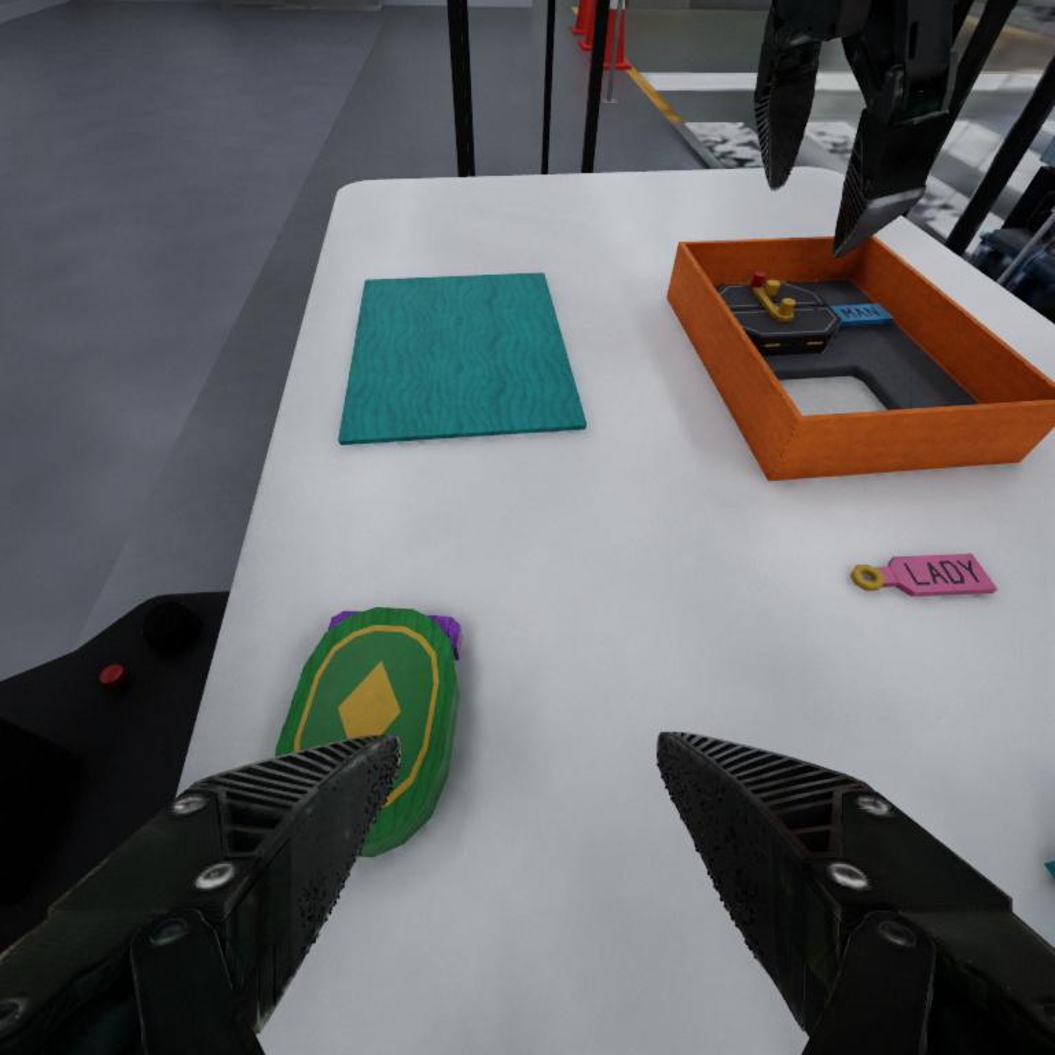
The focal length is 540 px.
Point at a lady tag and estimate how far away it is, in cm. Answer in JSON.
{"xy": [925, 576], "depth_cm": 26.7}
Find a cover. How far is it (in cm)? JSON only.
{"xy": [521, 372], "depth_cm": 37.4}
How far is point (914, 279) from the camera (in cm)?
38.8
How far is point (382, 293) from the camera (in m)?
0.44
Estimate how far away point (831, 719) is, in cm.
22.6
